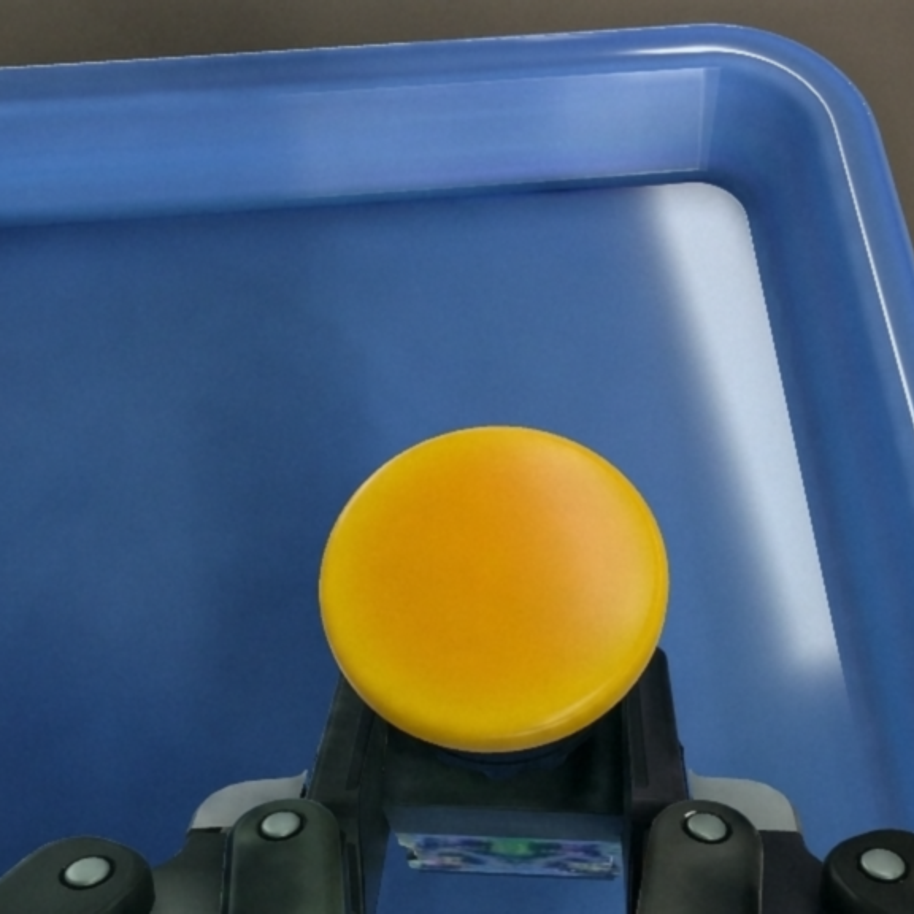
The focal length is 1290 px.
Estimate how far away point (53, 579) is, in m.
0.264
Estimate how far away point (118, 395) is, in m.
0.286
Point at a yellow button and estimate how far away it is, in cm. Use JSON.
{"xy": [546, 576], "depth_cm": 13.6}
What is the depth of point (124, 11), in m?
0.348
